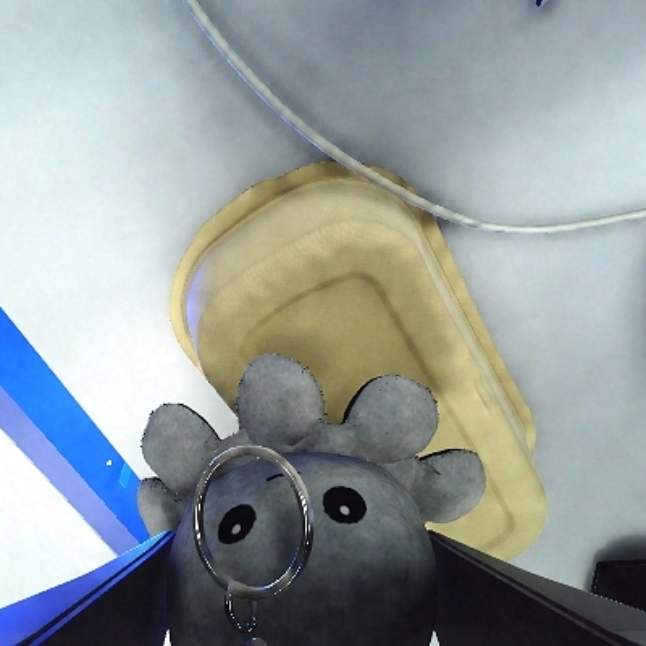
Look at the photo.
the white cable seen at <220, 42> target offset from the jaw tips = 0.9 inches to the left, then 4.3 inches up, then 3.6 inches forward
